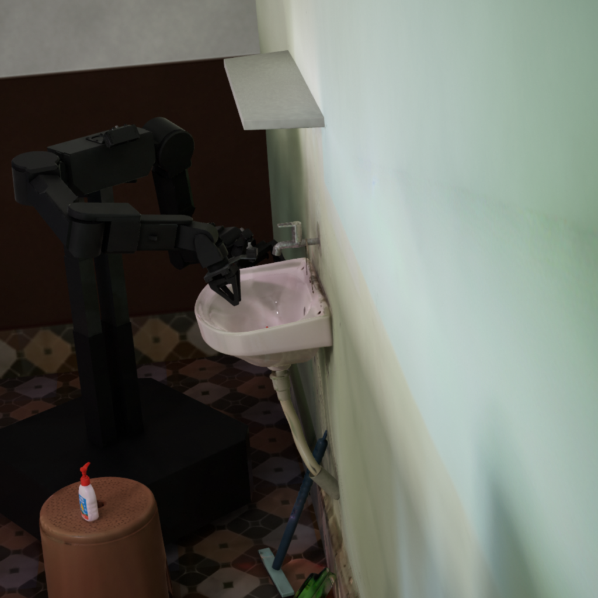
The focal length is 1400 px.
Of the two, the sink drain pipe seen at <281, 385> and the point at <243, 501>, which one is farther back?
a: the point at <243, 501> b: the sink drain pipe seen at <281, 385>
a
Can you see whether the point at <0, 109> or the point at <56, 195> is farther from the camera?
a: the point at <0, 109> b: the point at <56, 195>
a
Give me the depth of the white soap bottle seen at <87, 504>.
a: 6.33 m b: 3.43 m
b
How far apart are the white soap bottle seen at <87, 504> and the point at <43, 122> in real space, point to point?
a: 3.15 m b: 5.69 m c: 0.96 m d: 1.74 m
d
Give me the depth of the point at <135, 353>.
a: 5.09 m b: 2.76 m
a
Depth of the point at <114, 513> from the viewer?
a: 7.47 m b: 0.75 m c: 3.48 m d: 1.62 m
c
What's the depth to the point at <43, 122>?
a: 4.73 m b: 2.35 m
a
